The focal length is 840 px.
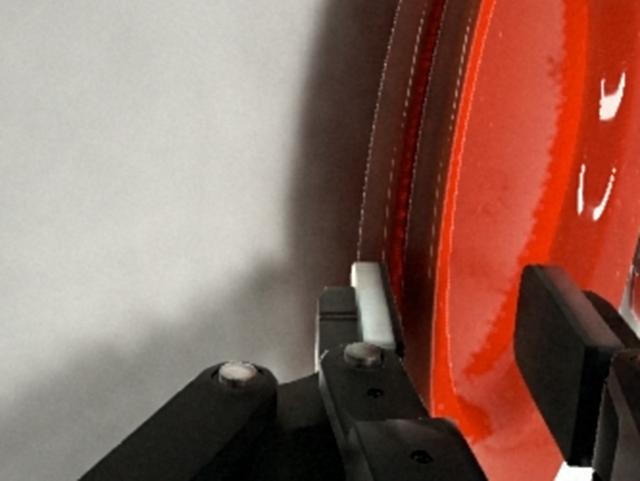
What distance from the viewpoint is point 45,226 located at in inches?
4.75

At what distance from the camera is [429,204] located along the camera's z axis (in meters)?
0.160

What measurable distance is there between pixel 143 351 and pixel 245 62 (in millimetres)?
56

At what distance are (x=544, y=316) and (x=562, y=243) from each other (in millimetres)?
210

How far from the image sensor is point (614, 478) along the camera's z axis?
11.9 cm

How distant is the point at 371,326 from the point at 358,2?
0.085 m

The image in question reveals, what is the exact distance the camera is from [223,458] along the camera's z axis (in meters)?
0.104

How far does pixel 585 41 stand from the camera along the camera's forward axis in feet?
1.068

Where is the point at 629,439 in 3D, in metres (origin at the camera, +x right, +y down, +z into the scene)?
(0.041, 0.026, 0.113)

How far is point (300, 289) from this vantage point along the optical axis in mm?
193

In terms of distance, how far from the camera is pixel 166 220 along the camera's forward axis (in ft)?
0.475

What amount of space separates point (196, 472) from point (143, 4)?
72mm

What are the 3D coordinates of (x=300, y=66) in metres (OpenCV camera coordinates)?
(-0.004, -0.036, 0.173)

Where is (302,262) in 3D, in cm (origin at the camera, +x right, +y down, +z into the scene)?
(-0.4, 0.5, 19.1)

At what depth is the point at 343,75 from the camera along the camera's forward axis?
7.45 inches

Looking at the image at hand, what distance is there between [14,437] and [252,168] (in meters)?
0.068

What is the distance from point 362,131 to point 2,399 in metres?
0.112

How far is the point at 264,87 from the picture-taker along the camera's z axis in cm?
16.3
